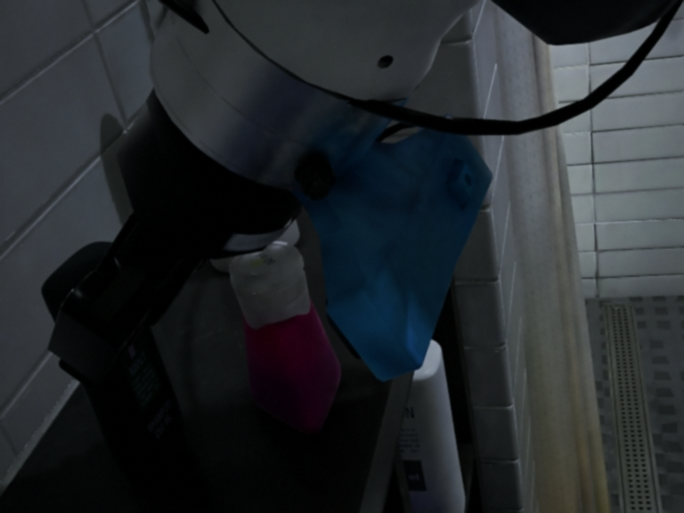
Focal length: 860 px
Question: Answer this for the image: the spot at (592, 125) closer to the camera than the pink bottle near (288, 347)? Write 1 for yes and 0 for no.
Answer: 0

Question: Answer this for the image: the spot at (394, 215) closer to the camera than the spot at (23, 433)? Write 1 for yes and 0 for no.
Answer: 1

Question: Answer this for the image: the spot at (589, 297) closer to the camera than the spot at (359, 334)? Write 1 for yes and 0 for no.
Answer: 0

Question: Answer this for the image: the spot at (80, 305) closer to the camera than the spot at (315, 60)? Write 1 for yes and 0 for no.
Answer: 0

Question: Can you measure the pink bottle near (288, 347) to the spot at (589, 297)? I need it in centimetres.
Answer: 170.7

